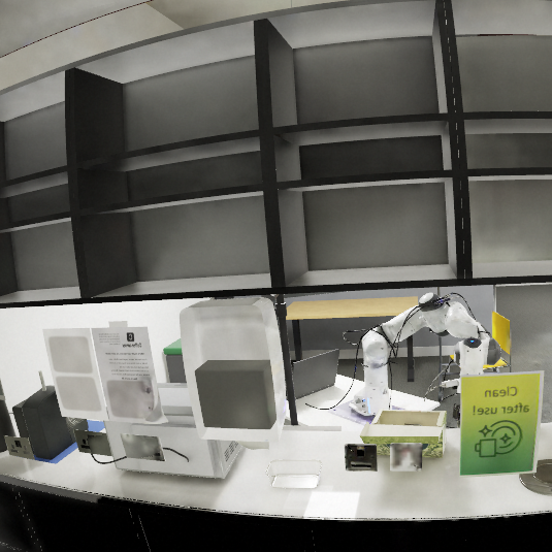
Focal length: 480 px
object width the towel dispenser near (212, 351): 0.28 m
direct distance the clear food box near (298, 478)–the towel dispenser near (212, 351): 0.48 m
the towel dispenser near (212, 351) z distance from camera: 1.37 m
